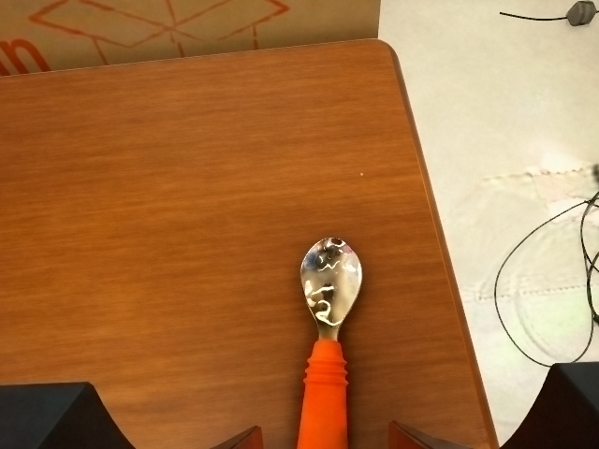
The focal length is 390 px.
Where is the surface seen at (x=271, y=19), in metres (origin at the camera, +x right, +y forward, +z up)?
(-0.017, 0.250, 0.130)

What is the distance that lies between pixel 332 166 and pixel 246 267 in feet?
0.237

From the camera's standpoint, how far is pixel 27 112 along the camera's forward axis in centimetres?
23.9

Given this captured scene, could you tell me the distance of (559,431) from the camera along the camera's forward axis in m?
0.045

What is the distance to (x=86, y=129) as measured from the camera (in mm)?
233

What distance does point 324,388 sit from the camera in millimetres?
169

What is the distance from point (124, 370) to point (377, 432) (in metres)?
0.117

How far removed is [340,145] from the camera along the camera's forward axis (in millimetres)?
221

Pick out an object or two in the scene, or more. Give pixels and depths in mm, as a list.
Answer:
- spoon (343, 270): 186 mm

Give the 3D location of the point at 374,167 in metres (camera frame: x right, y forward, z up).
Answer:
(0.042, 0.215, 0.031)

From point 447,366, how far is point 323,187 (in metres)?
0.107

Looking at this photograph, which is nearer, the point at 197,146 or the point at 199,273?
the point at 199,273

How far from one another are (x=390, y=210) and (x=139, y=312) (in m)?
0.135

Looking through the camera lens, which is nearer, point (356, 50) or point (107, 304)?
point (107, 304)

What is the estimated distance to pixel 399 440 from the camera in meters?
0.124

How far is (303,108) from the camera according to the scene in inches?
9.09

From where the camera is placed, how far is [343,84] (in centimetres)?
23.6

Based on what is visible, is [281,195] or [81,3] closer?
[281,195]
